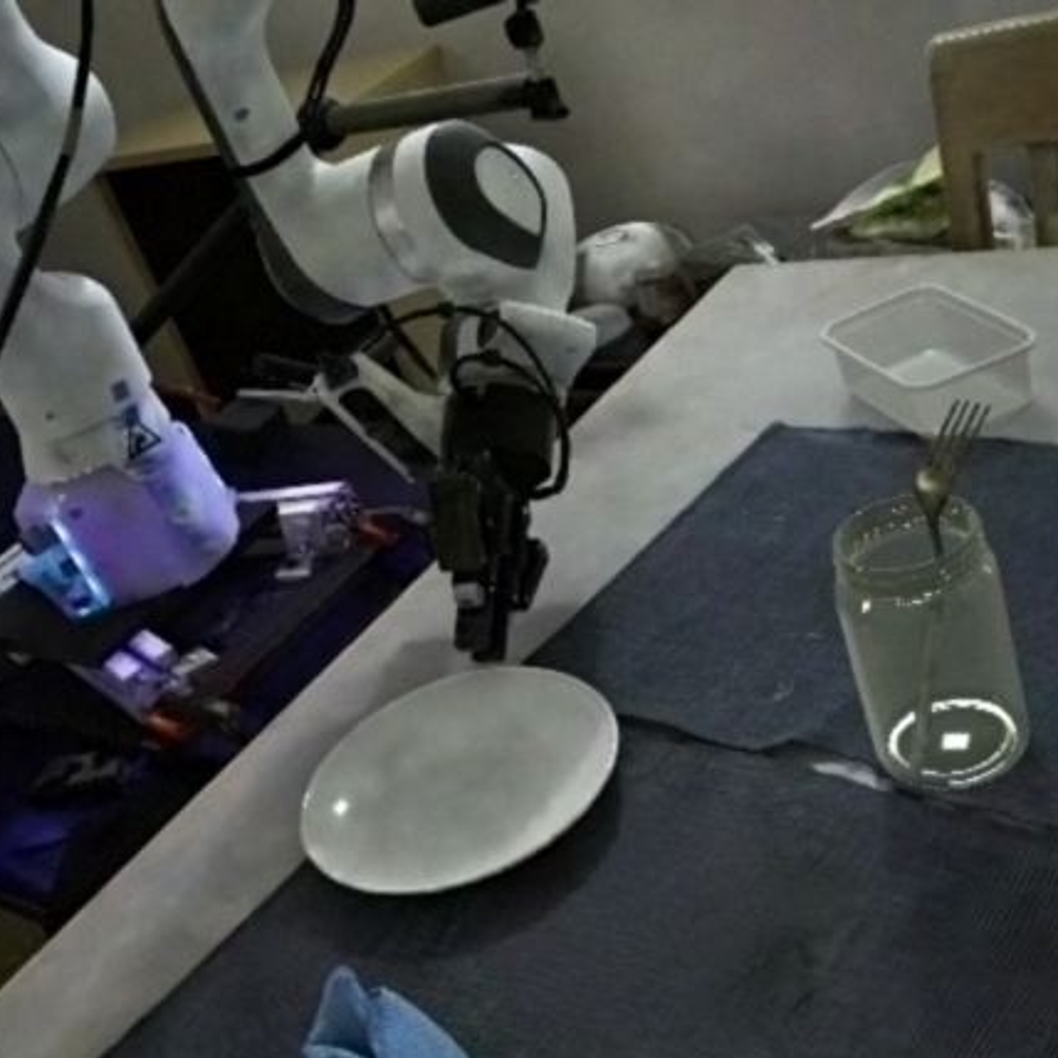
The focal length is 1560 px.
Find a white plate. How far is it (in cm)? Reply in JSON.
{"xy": [517, 745], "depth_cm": 94.5}
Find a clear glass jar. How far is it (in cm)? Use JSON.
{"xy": [920, 683], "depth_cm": 76.0}
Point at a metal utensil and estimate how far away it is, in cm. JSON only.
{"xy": [933, 485], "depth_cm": 76.8}
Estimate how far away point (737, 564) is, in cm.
104.0
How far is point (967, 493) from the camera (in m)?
1.017
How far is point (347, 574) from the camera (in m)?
1.243
